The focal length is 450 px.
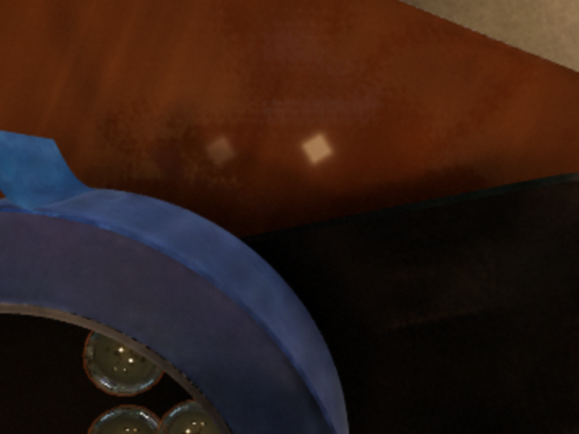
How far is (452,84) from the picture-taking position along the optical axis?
0.353 feet

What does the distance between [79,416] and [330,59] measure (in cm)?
10.1

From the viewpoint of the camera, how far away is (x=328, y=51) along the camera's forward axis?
0.108m

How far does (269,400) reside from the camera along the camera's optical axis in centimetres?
7.2

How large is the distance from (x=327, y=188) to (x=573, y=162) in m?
0.063

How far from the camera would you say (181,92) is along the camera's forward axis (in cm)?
11.1

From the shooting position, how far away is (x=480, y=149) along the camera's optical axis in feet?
0.359

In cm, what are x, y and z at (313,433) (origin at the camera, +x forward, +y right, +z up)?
(7.2, 0.4, -3.2)

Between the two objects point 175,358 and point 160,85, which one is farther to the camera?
point 160,85

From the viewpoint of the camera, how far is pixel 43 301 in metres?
0.071

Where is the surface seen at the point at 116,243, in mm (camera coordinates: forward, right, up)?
(69, -25, -3)

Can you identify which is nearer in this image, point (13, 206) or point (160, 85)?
point (13, 206)

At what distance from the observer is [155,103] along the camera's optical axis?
112 mm

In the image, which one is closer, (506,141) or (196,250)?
(196,250)

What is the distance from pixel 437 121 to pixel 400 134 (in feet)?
0.033

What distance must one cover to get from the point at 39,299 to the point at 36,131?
0.060 meters

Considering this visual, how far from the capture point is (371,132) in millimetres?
110

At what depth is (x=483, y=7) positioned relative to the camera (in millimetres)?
815

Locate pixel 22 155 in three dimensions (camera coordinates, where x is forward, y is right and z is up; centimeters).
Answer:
(7.6, -4.3, 1.0)

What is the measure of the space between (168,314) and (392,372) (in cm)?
5.4
